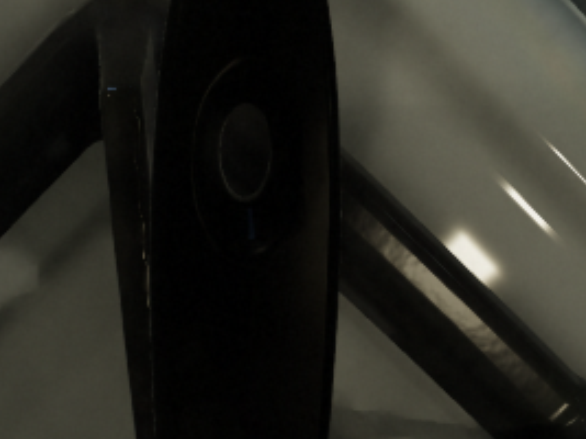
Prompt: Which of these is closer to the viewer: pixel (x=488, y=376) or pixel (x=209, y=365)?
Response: pixel (x=209, y=365)

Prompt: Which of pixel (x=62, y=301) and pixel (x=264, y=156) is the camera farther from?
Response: pixel (x=62, y=301)

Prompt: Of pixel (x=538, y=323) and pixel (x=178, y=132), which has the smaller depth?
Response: pixel (x=178, y=132)

